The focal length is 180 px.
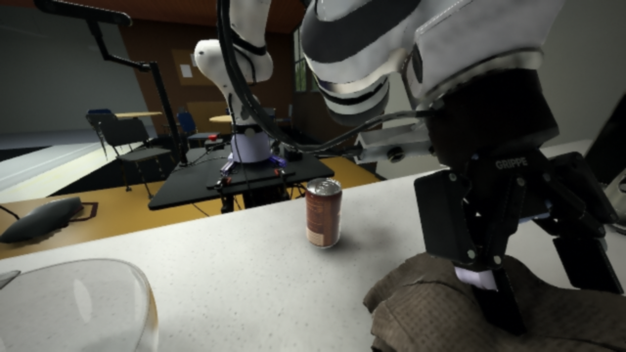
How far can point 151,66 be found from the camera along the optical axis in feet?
2.09

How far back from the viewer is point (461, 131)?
5.43 inches

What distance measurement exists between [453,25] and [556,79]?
5.333 feet

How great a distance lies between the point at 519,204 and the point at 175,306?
34.7 cm

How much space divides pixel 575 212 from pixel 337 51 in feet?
0.71

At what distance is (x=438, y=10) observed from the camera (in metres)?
0.14

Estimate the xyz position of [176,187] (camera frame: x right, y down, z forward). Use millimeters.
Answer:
(-460, 38, 614)

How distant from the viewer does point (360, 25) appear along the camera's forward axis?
15.2 centimetres

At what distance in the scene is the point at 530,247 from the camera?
0.30 meters

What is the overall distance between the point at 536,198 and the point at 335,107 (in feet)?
0.70

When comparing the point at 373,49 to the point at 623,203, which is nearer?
the point at 373,49

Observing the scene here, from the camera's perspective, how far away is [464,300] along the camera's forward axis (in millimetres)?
126

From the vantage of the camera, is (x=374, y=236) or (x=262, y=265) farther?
(x=374, y=236)

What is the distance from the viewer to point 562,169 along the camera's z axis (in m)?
0.14

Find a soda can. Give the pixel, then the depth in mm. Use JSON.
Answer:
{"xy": [317, 213], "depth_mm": 267}

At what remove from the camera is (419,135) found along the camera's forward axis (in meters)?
0.21

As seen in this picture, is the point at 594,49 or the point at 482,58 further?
the point at 594,49

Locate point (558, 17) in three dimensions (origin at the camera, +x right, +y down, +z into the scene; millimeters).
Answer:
(1306, -847, 972)
